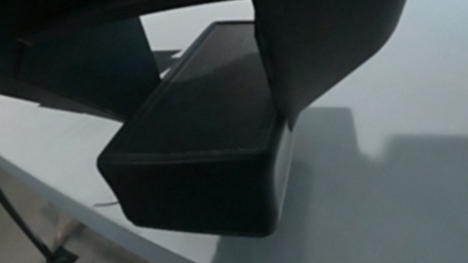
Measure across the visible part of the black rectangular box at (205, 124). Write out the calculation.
Physical size ≈ 5.3 cm
Edges: (131, 116), (294, 134)
Size in the image = √((294 − 131)² + (134 − 116)²) = 164 px
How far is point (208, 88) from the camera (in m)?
0.110
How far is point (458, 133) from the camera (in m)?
0.153
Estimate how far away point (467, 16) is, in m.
0.333
